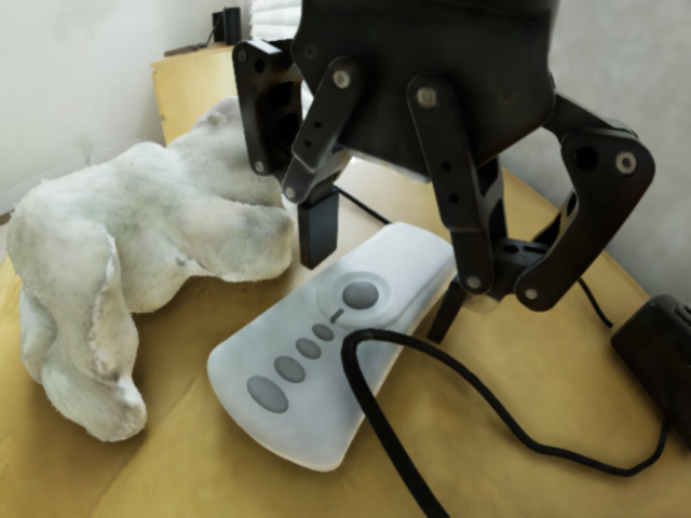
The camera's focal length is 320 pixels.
Looking through the camera, the white fluffy toy at column 105, row 271 is about 0.088 m away.
The spot at pixel column 651, row 70 is at a depth of 0.129 m.
Of the two, the spot at pixel column 97, row 409 and the spot at pixel column 498, row 83, the one nearest the camera is the spot at pixel column 498, row 83.
Of the spot at pixel column 309, row 50 and the spot at pixel column 192, row 105, the more distant from the viewpoint is the spot at pixel column 192, row 105.
From the viewpoint of this photo, the spot at pixel column 483, row 254 is 0.087 m away.
Relative to the camera, the spot at pixel column 139, row 504 sits at a depth of 0.080 m.
The spot at pixel column 139, row 504 and the white fluffy toy at column 105, row 271 sit about 0.092 m from each other.
